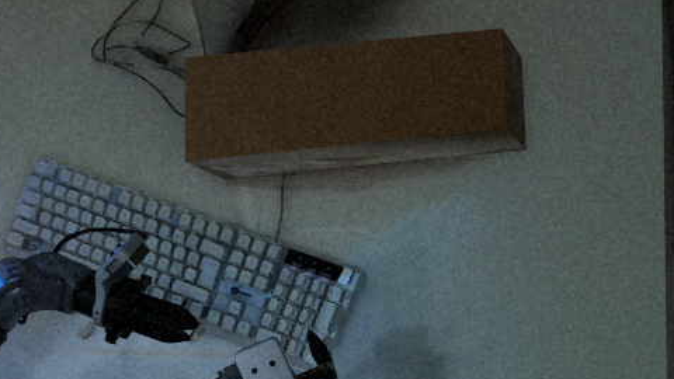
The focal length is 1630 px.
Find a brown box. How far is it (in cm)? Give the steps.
Position in the image: (347, 117)
Endpoints: (185, 120), (523, 89)
Size in pixels = √((523 − 185)² + (120 − 89)²) = 339 px
Real size ≈ 37.2 cm
Depth = focal length × real size ÷ size in pixels = 1630 × 37.2 ÷ 339 = 178.9 cm
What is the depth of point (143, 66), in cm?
203.7
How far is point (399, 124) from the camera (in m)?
1.754
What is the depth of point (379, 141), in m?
1.758
